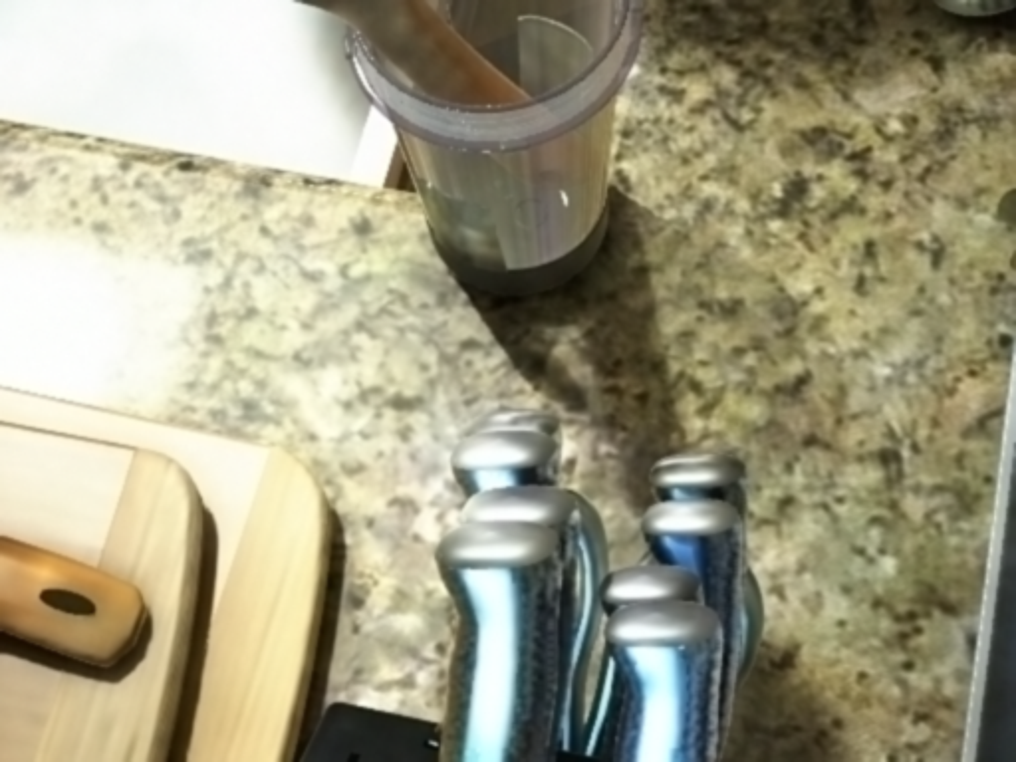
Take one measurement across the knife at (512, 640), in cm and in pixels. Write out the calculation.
Actual span: about 2.5 cm
Edge pixels: (454, 640), (557, 640)
Span in the image = 557 - 454 = 103 px
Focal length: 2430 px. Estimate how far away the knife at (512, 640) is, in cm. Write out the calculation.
Distance from the camera = focal length * actual span / span in the image = 2430 * 2.5 / 103 = 59.0 cm
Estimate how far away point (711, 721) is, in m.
0.58
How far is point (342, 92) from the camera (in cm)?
116.5
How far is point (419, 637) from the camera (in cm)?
90.6
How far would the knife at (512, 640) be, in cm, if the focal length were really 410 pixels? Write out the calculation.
Distance from the camera = focal length * actual span / span in the image = 410 * 2.5 / 103 = 10.0 cm
